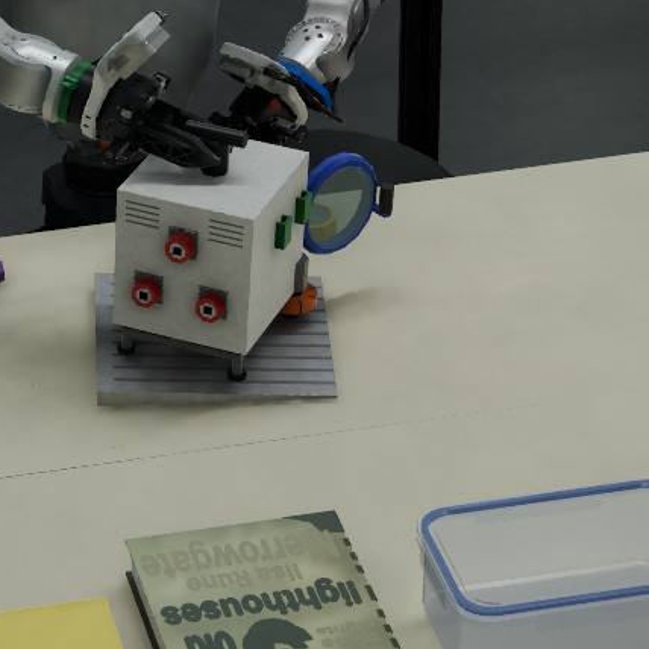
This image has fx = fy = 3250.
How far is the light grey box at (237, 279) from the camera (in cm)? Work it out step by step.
Real size: about 18.7 cm
Edges: (222, 357), (266, 142)
Apparent size = sqrt((266 - 222)^2 + (357 - 142)^2) = 219 px
Depth = focal length * real size / apparent size = 3250 * 18.7 / 219 = 277.5 cm
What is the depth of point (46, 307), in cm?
285.4
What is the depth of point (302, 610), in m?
2.40
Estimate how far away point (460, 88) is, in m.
4.88
